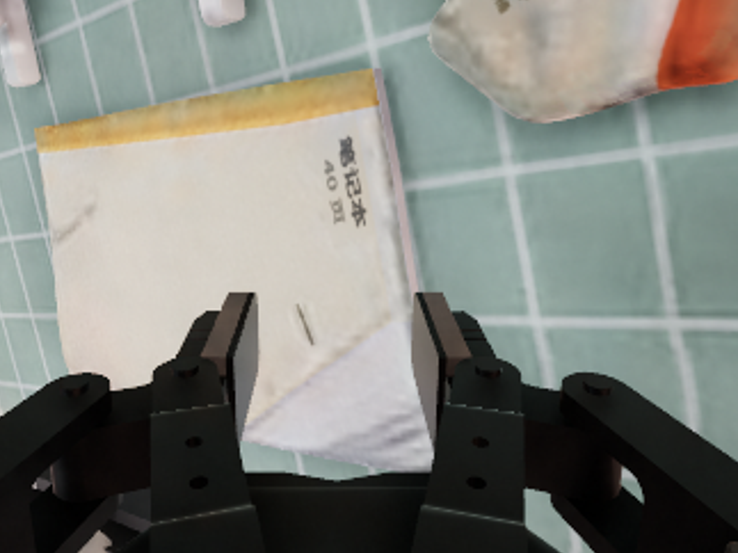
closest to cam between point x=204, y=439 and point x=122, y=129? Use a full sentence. In this photo, of point x=204, y=439 and point x=122, y=129, the one closer to the camera is point x=204, y=439.
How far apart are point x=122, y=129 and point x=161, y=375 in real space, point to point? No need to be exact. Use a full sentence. The 3D distance between point x=122, y=129 and point x=161, y=375 comes to 8 inches.
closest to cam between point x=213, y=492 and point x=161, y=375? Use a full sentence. Of the two, point x=213, y=492 and point x=161, y=375, the one nearest the camera is point x=213, y=492.
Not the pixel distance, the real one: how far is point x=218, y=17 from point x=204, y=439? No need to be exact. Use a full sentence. In the real scene, point x=218, y=17 and point x=204, y=439 are separated by 7 inches, point to point.
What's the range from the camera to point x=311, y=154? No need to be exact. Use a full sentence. Looking through the camera, point x=311, y=154 is about 9 inches away.
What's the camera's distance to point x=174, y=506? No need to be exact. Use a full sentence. From the lens, point x=174, y=506 is about 3 inches away.
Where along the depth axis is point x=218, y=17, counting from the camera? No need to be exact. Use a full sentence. Along the camera's viewing axis, point x=218, y=17 is 9 inches out.
